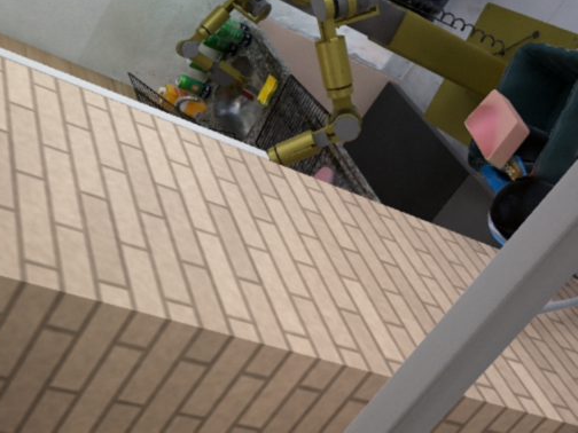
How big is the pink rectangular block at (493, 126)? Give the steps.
Physical size ≈ 17.9 cm
Endpoints: (474, 109), (517, 147)
Apparent size = √((517 − 474)² + (147 − 109)²) = 57 px
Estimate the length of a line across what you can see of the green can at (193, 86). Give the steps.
Physical size ≈ 16.3 cm
Endpoints: (175, 79), (210, 93)
Apparent size = √((210 − 175)² + (93 − 79)²) = 38 px
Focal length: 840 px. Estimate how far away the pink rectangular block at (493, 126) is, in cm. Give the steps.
Distance = focal length × physical size / apparent size = 840 × 17.9 / 57 = 263.8 cm
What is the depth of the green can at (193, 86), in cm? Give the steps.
Distance = focal length × physical size / apparent size = 840 × 16.3 / 38 = 360.3 cm
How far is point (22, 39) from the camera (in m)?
3.381
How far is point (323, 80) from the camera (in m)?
2.266
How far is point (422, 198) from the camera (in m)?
3.455
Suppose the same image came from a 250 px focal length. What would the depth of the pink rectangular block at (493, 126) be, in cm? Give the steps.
Distance = focal length × physical size / apparent size = 250 × 17.9 / 57 = 78.5 cm
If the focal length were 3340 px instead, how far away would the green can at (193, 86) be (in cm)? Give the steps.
Distance = focal length × physical size / apparent size = 3340 × 16.3 / 38 = 1432.7 cm
